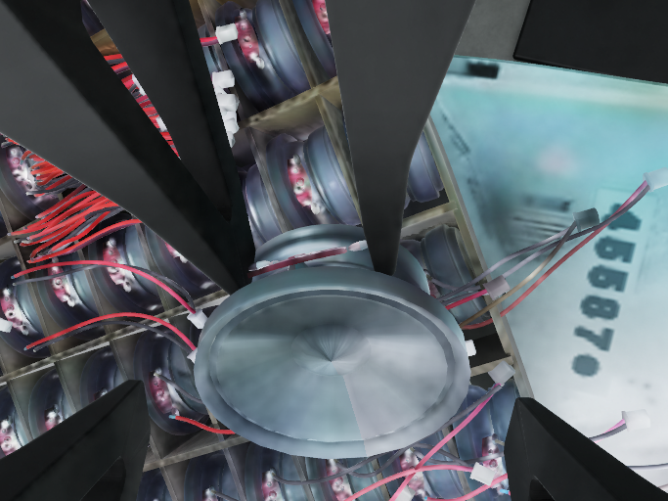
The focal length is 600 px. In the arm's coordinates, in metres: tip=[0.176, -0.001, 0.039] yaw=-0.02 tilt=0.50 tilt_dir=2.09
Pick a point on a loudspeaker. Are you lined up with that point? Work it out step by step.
Loudspeaker: at (275, 475)
Where the gripper would land: (346, 390)
Gap right in the image ≈ -0.054 m
Gap up in the image ≈ -0.073 m
Image right, in the arm's axes = (cos(yaw), sin(yaw)) = (cos(-0.02), sin(-0.02)) = (1.000, -0.020)
Image up, in the arm's axes = (-sin(yaw), cos(yaw)) = (0.020, 1.000)
Move = gap right × image right + gap up × image up = -0.054 × (1.000, -0.020) + (-0.073) × (0.020, 1.000) = (-0.055, -0.072) m
Target = tip + move = (0.176, -0.001) + (-0.055, -0.072) = (0.121, -0.073) m
Distance to move = √((-0.055)² + (-0.072)²) = 0.091 m
Lined up (within 0.02 m)? 0.091 ≥ 0.02, so no
